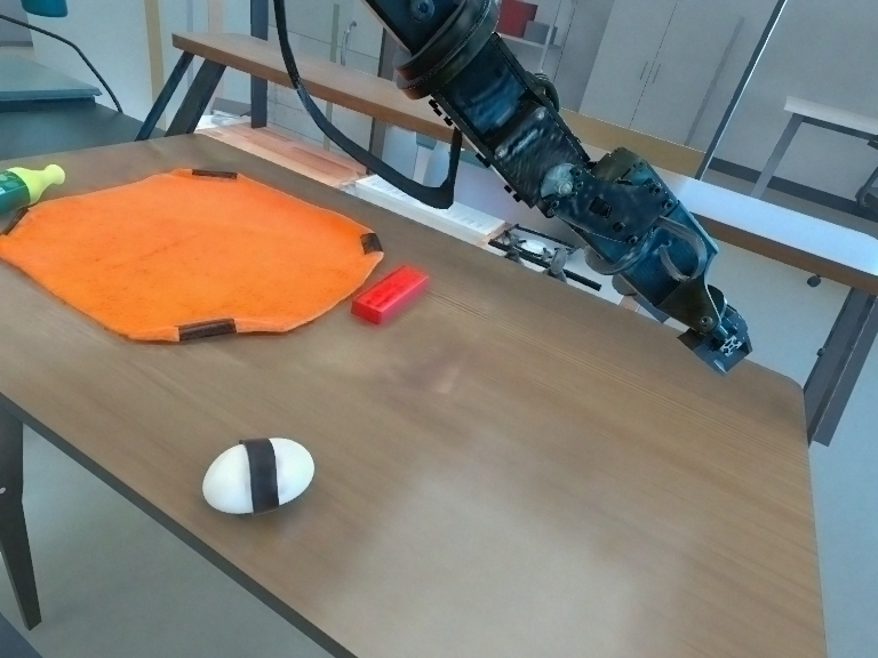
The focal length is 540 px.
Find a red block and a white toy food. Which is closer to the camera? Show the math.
Red block: pixel (406, 280), depth ≈ 48.7 cm
White toy food: pixel (234, 481), depth ≈ 26.1 cm
Compare the depths: 26.1 < 48.7
Closer: white toy food
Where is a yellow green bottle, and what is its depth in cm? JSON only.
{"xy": [22, 193], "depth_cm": 47.3}
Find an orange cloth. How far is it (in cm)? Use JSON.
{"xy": [201, 231], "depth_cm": 51.5}
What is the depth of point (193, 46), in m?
0.632
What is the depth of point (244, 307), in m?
0.426
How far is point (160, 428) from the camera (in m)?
0.315
